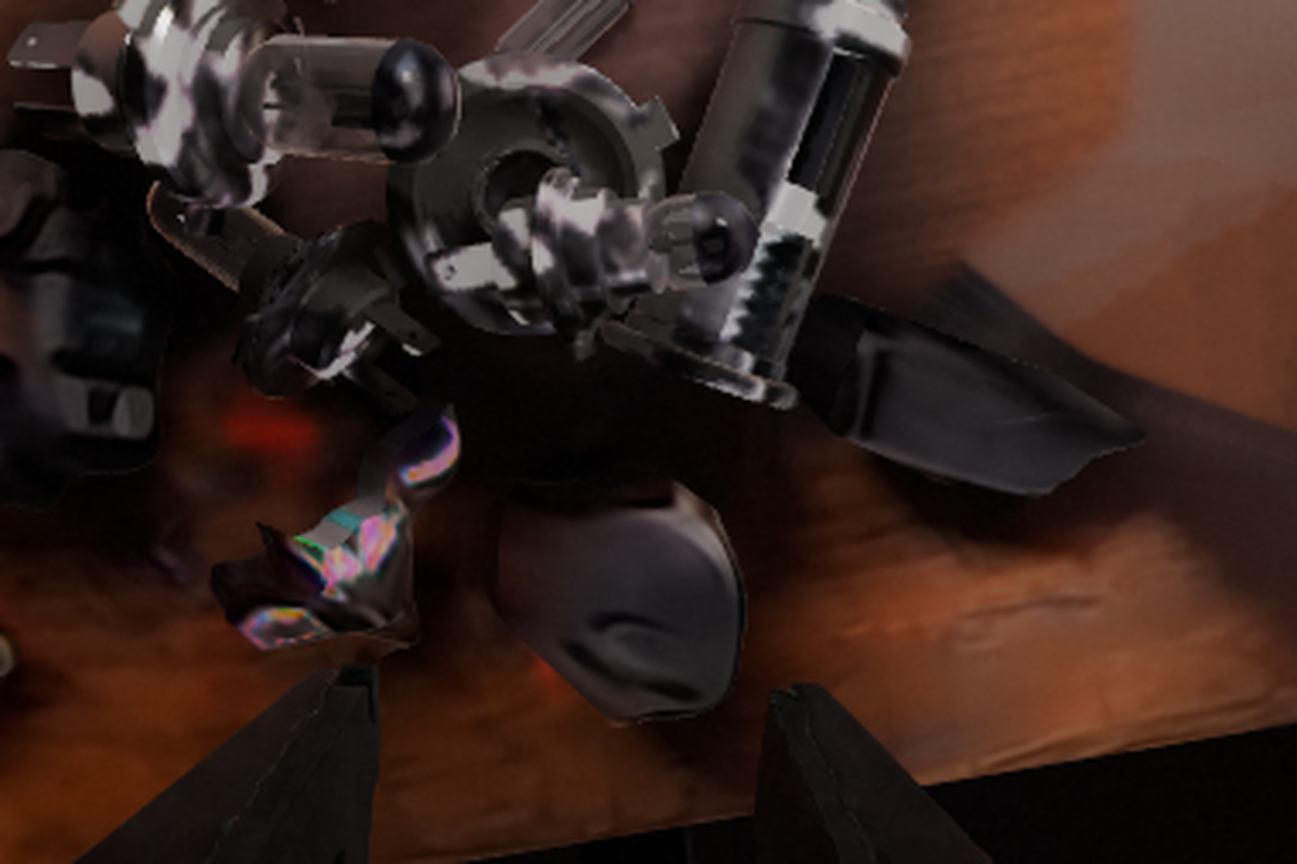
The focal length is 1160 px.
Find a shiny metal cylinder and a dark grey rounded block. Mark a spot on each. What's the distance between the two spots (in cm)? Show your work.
Shiny metal cylinder: at (769, 141), depth ≈ 16.1 cm
Dark grey rounded block: at (595, 589), depth ≈ 17.8 cm
Gap across the image ≈ 7.0 cm
Depth gap = 17.8 - 16.1 = 1.7 cm
Total distance = √(gap across the image² + depth gap²) = √(7.0² + 1.7²) = 7.2 cm
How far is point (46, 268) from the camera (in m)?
0.169
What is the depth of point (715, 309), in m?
0.162
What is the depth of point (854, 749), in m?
0.080
